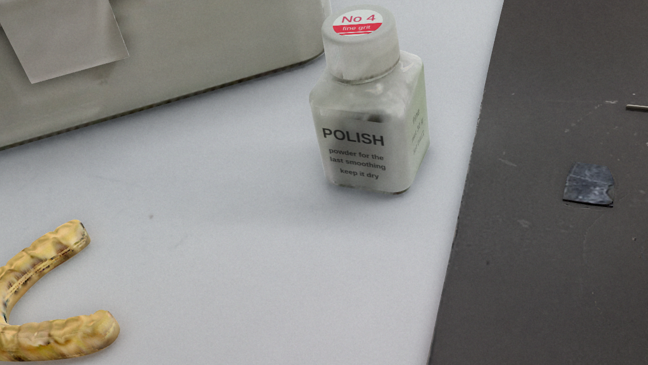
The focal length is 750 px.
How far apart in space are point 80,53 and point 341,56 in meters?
0.14

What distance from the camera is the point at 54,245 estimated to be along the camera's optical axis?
320mm

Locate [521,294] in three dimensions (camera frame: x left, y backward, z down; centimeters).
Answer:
(-7.1, -27.2, 4.0)

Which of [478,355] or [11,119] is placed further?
[11,119]

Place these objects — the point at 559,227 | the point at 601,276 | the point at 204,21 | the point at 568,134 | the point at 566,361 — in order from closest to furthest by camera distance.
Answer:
1. the point at 566,361
2. the point at 601,276
3. the point at 559,227
4. the point at 568,134
5. the point at 204,21

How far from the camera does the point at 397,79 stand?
30.1cm

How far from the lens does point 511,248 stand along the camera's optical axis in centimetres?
28.9

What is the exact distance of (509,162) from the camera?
0.33m

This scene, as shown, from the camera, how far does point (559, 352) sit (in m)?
0.25

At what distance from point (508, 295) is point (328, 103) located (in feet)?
0.34

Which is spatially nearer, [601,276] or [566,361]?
[566,361]

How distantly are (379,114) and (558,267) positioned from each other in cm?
8.9

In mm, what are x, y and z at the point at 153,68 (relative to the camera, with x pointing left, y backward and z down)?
(89, -391, -60)

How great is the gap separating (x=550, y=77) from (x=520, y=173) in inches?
2.90

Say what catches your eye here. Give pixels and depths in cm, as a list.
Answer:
- white polish powder bottle [391, 154]: 31.0 cm

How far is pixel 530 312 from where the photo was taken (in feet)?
0.87

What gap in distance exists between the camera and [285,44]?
0.41 meters

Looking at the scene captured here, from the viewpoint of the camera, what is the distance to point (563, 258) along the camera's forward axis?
0.28 metres
